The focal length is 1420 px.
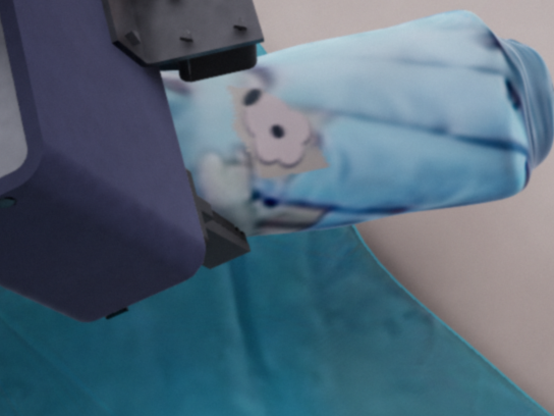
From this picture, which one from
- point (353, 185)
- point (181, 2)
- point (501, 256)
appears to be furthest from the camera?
point (501, 256)

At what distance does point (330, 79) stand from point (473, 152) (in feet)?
0.18

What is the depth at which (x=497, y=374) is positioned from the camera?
1.781 ft

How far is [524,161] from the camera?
19.06 inches

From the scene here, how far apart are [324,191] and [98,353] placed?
0.12 m

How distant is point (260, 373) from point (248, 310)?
0.090 ft

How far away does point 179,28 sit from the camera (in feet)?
1.36

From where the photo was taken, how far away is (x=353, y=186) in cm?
47.7

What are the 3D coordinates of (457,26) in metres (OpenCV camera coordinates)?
(0.063, -0.063, 0.491)

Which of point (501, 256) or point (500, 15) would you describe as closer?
point (501, 256)

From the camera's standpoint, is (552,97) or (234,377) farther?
(234,377)

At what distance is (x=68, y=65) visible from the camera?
35.9 cm

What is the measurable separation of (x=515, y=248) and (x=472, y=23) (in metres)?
0.12

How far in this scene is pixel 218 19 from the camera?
0.41 m

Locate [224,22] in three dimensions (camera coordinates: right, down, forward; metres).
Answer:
(-0.015, -0.054, 0.414)

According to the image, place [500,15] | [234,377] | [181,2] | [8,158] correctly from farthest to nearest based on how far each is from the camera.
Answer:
1. [500,15]
2. [234,377]
3. [181,2]
4. [8,158]

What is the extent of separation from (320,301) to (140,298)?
16.8 cm

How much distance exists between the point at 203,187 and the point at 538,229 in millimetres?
178

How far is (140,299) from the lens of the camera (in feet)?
1.31

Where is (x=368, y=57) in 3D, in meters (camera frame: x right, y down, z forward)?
(0.031, -0.051, 0.480)

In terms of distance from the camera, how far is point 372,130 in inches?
18.62

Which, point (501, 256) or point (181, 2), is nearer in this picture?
point (181, 2)

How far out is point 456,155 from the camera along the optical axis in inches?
18.85
